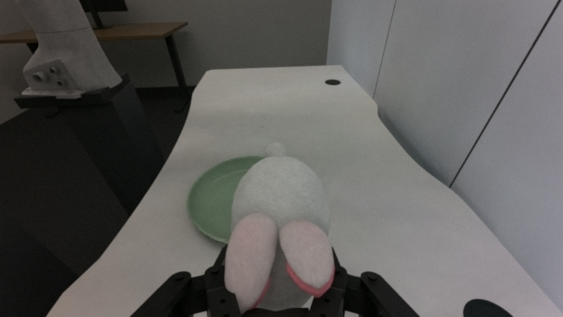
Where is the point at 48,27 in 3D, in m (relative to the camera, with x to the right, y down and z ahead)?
(-0.522, -0.292, 0.519)

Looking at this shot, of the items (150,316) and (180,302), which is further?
(180,302)

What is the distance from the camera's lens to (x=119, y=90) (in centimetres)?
67.3

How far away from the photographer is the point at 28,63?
0.566 meters

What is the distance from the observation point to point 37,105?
588mm

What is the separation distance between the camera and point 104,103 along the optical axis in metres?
0.603

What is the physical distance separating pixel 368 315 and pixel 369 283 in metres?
0.018

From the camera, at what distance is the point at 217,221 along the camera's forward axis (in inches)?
14.79

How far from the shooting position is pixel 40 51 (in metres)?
0.551

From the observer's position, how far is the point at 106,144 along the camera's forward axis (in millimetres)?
692

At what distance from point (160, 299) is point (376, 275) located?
0.368 ft

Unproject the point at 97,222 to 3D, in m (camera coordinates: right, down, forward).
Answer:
(-1.047, 0.364, 1.318)

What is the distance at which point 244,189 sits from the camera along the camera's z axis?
6.70 inches

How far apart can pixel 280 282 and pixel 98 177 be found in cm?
197.4

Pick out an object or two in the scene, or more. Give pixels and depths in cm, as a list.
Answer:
- white rabbit doll (266, 228): 13.2 cm

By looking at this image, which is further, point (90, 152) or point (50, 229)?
point (50, 229)

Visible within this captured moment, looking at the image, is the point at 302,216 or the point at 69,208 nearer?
the point at 302,216

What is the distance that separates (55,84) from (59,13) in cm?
17.2
